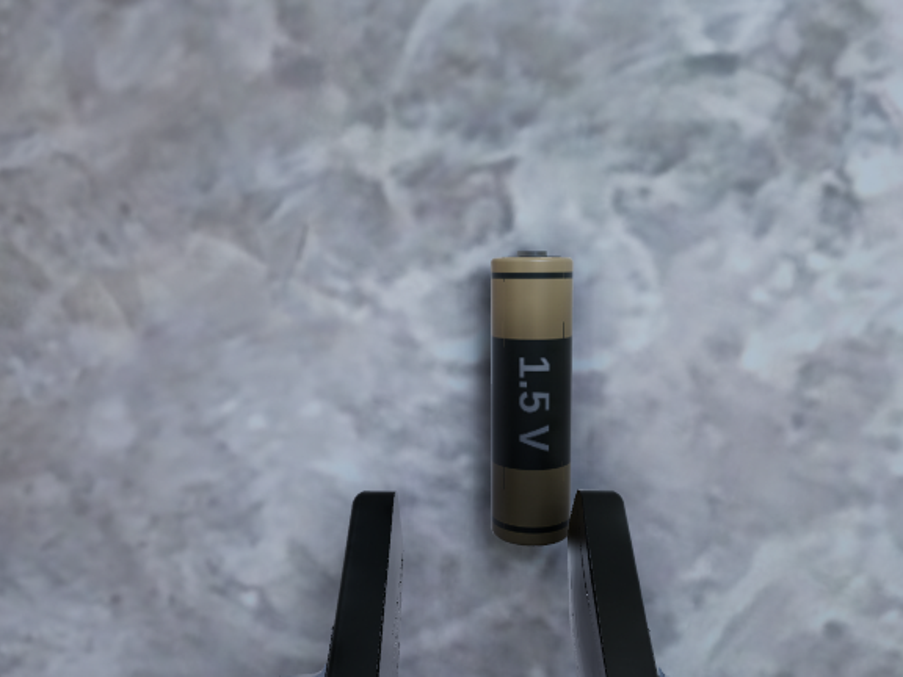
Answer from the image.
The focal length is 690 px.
side-to-side offset of the battery at pixel (x=546, y=315) from fingertips
Answer: 10 mm right
my fingertips and point (x=124, y=36), less than 44 mm apart?
[A] Yes [B] No
Answer: [B]
Left or right: which way must the jaws travel to line up with point (x=759, y=522)?
[A] left [B] right
Answer: [B]
Determine how far the end effector tips are from point (x=784, y=441).
[A] 60 mm [B] 36 mm [C] 22 mm
Answer: [A]
What advance is still needed to bring the fingertips level with the battery at pixel (x=546, y=315)?
[A] 6 mm [B] 12 mm [C] 24 mm
Answer: [C]
